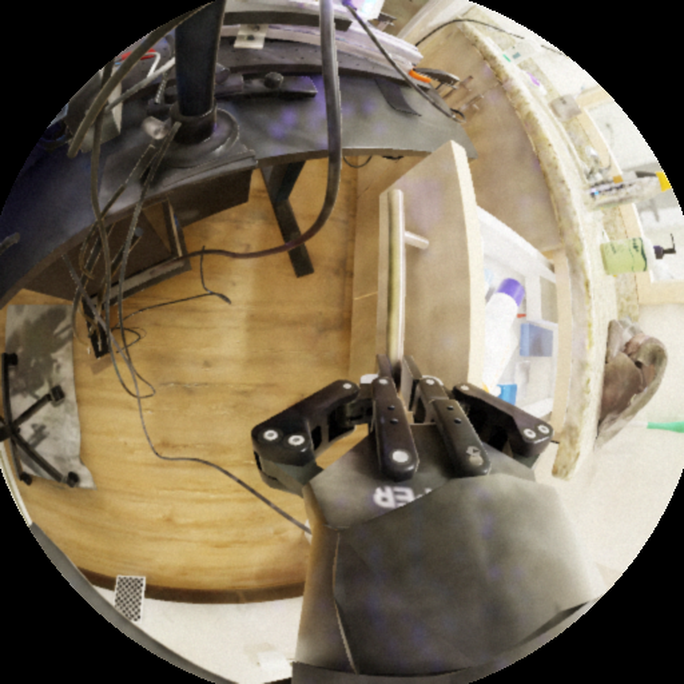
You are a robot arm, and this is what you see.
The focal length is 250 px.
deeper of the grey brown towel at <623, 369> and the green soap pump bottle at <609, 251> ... the green soap pump bottle
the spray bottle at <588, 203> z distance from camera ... 0.232 meters
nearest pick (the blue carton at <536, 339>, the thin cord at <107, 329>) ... the thin cord
